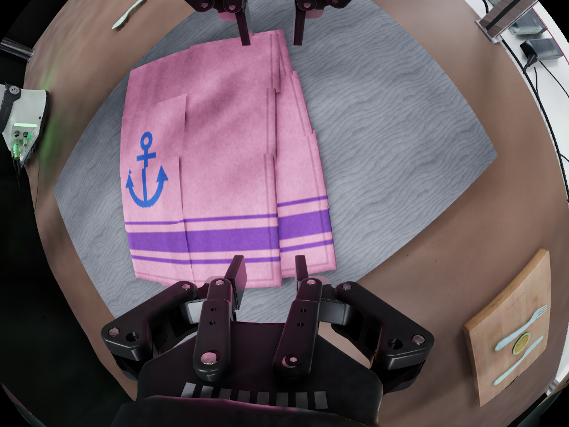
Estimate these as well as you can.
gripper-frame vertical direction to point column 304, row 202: up
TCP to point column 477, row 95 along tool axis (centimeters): 12
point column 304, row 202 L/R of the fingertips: right
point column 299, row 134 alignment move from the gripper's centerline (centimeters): right: 2, up: 10
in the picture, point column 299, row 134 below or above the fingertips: above
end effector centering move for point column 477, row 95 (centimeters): right: 32, up: 20
